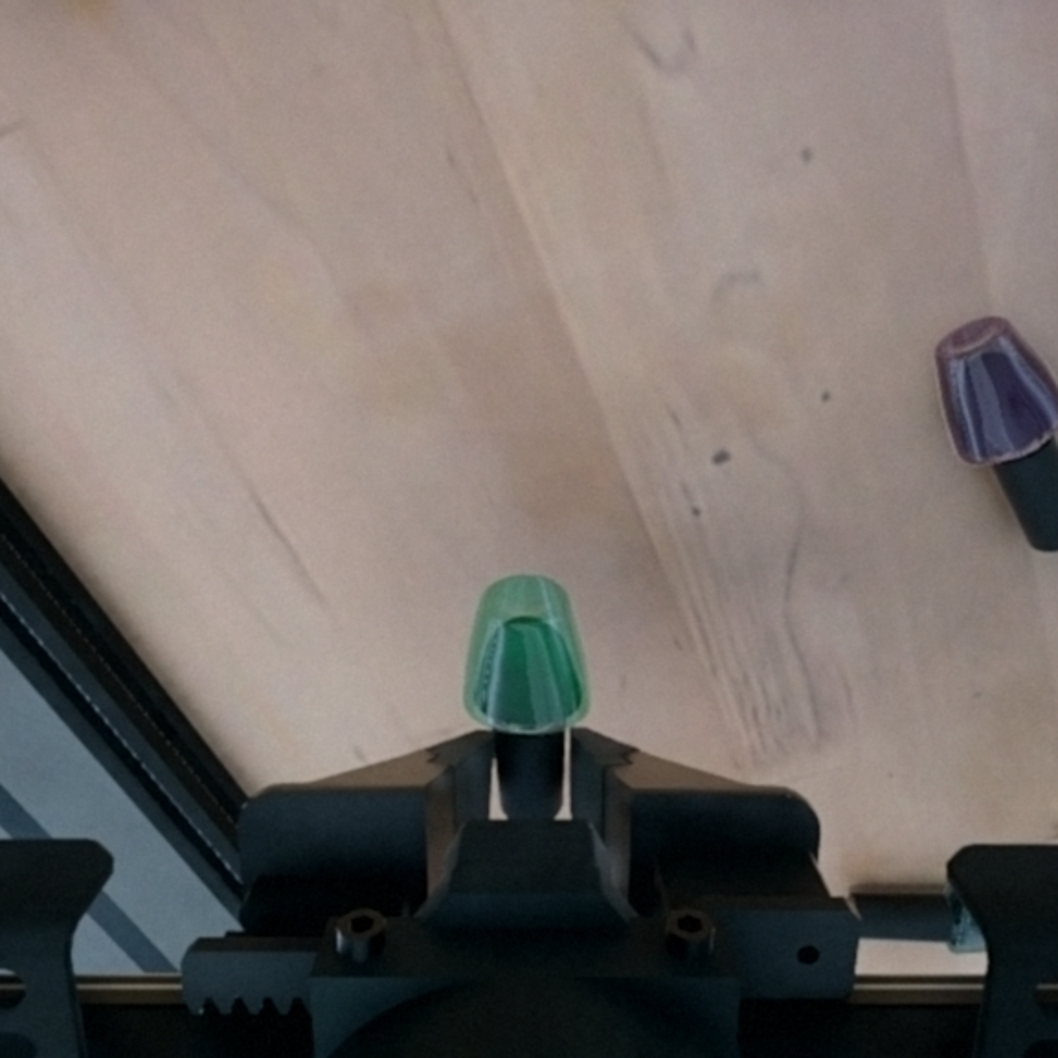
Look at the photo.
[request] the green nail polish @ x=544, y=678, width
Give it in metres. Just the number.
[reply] 0.023
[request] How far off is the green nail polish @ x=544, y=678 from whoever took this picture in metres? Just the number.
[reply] 0.174
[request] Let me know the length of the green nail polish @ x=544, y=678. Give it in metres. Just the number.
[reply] 0.033
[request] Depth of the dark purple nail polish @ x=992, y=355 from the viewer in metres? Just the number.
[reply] 0.199
